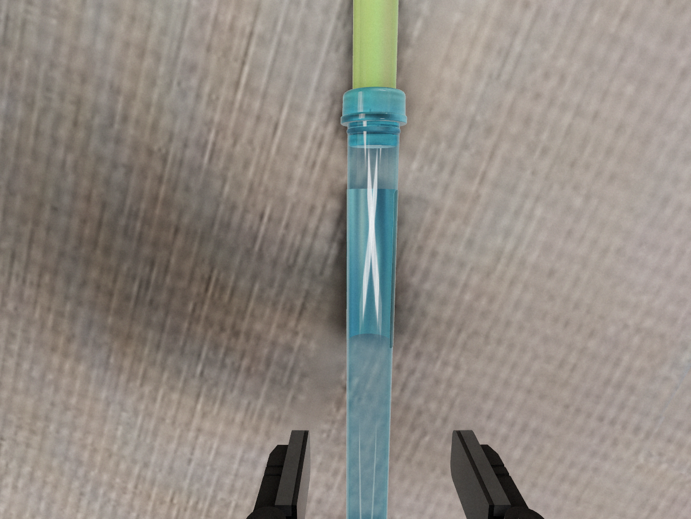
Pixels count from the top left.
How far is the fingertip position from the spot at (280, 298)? It measures 9.9 centimetres.
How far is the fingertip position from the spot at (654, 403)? It measures 18.9 centimetres.
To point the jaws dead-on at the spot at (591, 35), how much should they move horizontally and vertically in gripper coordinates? The gripper should go 10.6 centimetres right and 17.3 centimetres up.
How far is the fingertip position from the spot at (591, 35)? It measures 21.7 centimetres.
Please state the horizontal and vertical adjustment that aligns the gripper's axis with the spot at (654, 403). To center the spot at (654, 403) on the tool axis, the gripper moves 17.1 centimetres right and 2.7 centimetres down.
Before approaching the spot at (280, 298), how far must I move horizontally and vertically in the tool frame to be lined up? Aligning the claw with the spot at (280, 298) in the end effector's frame takes 5.1 centimetres left and 3.9 centimetres up.
